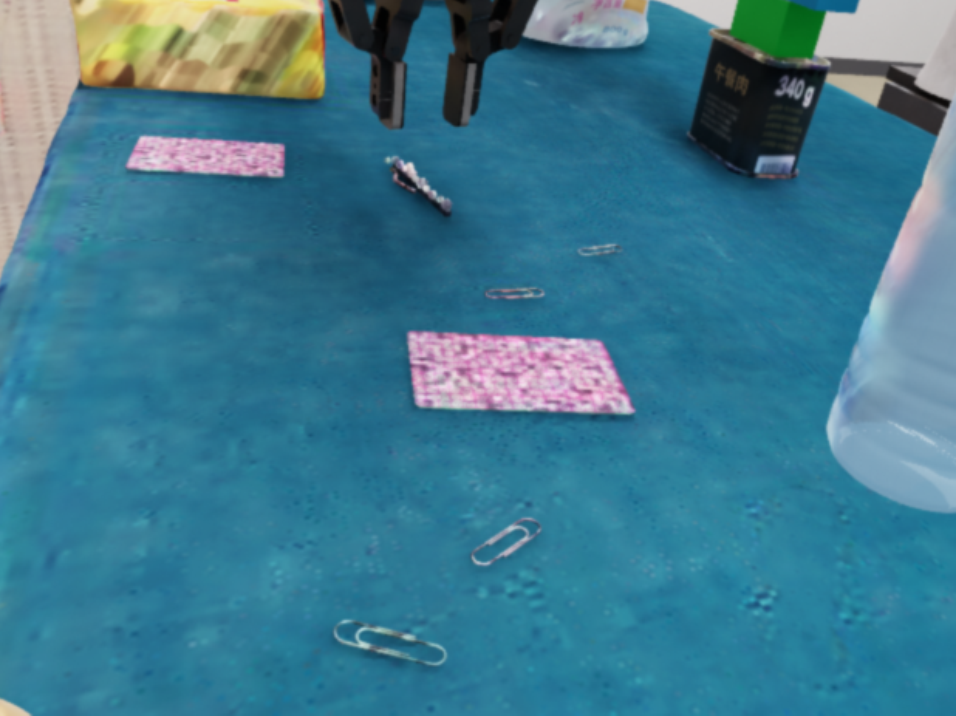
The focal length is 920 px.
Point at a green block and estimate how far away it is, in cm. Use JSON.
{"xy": [771, 20], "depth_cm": 61.7}
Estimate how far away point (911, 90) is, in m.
0.964
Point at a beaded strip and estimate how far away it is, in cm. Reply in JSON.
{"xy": [396, 167], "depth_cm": 57.0}
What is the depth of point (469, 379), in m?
0.373
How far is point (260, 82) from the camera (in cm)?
67.0
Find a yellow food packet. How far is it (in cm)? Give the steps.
Pixel: (221, 13)
Opposite edges: (74, 27), (324, 41)
Size in pixels = sqrt((324 - 74)**2 + (41 - 27)**2) = 250 px
Real size ~ 17.0 cm
Depth = focal length * real size / size in pixels = 920 * 17.0 / 250 = 62.6 cm
